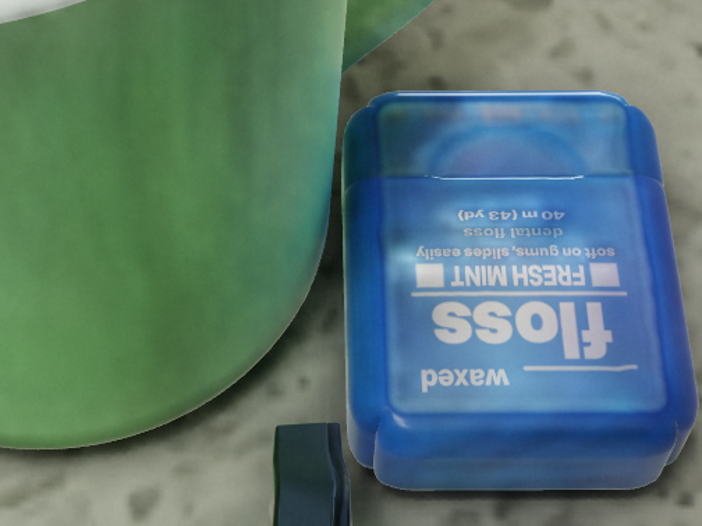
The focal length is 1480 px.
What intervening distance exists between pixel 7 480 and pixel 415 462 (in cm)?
5.1

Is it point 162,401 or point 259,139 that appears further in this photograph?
point 162,401

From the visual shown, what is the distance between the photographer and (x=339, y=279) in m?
0.197

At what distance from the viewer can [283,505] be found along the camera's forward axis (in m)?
0.142

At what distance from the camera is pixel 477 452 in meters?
0.169

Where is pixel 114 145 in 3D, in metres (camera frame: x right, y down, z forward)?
(-0.020, -0.010, 0.127)

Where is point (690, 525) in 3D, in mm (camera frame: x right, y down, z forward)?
(41, 32, 180)

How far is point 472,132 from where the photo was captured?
189 millimetres

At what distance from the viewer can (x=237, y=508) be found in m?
0.179

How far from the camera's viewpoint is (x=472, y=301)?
0.578ft

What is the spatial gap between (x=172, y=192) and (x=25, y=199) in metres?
0.015

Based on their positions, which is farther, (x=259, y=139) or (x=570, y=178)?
(x=570, y=178)

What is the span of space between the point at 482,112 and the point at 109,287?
0.064 meters

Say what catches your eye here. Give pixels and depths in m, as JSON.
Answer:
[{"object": "blue floss case", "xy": [549, 317], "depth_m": 0.175}]

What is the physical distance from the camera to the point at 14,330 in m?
0.150

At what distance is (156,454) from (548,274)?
0.173 feet

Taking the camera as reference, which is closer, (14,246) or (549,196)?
(14,246)

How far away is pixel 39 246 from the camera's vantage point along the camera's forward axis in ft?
0.448
